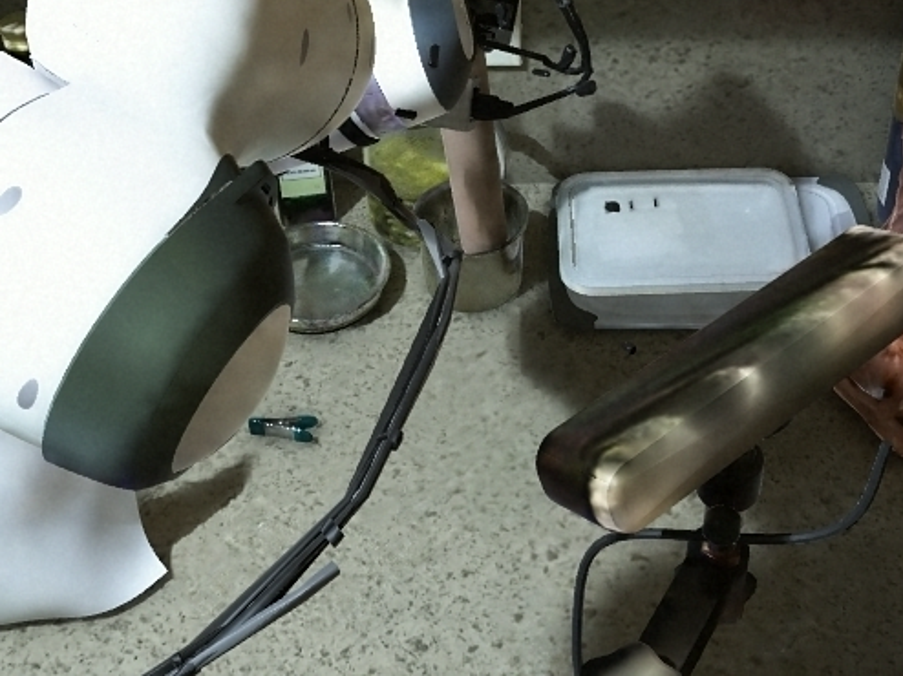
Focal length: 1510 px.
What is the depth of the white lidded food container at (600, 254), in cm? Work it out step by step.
Physical size ≈ 23.1 cm
Opposite edges: (557, 235), (804, 227)
Size in pixels = √((804 - 557)² + (235 - 227)²) = 247 px
Distance = focal length × physical size / size in pixels = 1510 × 23.1 / 247 = 141.2 cm
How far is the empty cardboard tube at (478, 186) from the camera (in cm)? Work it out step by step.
Physical size ≈ 4.1 cm
Opposite edges: (451, 191), (500, 182)
Size in pixels = √((500 - 451)² + (191 - 182)²) = 50 px
Distance = focal length × physical size / size in pixels = 1510 × 4.1 / 50 = 123.8 cm
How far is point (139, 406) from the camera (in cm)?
46.6
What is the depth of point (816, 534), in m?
0.538
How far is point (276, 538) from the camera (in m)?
1.171
